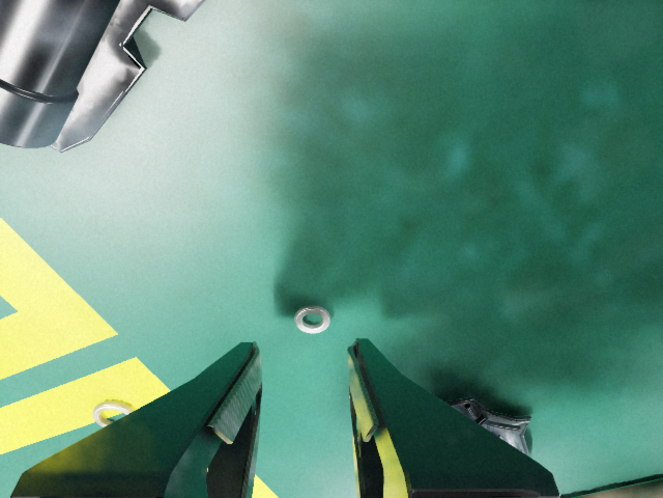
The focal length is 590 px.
The width of the small metal washer @ [320, 309] is 11 mm.
Relative to the camera, the small metal washer @ [320, 309] sits at a depth of 169 mm.
